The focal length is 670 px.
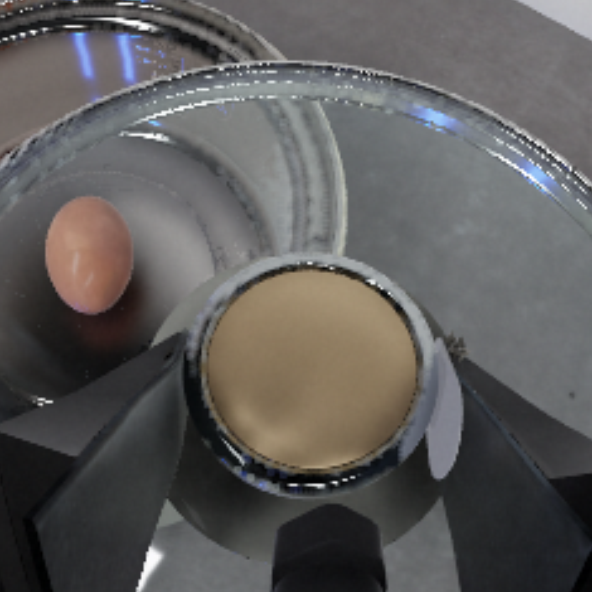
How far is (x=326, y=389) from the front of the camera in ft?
0.365

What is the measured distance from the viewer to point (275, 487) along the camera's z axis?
0.353 feet

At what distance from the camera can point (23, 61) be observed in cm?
30.2

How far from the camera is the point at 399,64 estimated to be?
45.2cm

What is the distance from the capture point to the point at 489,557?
91 millimetres

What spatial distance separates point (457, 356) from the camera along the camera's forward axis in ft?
0.397

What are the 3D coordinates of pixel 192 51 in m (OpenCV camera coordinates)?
(-0.049, -0.112, 0.292)

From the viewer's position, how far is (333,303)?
0.118 meters

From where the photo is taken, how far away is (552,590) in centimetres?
7.2

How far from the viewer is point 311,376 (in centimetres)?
11.2
